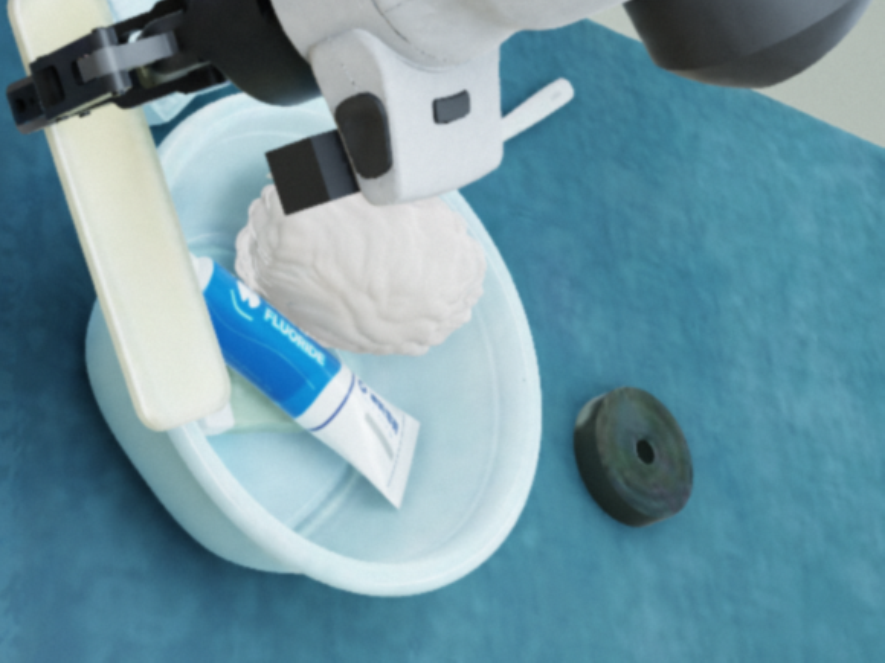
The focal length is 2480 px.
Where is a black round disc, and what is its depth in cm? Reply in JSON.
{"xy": [624, 468], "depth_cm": 140.5}
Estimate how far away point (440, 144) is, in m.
0.919
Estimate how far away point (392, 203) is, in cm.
91.2
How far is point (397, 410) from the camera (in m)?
1.278
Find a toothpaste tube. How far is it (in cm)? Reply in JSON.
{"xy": [339, 404], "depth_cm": 122.8}
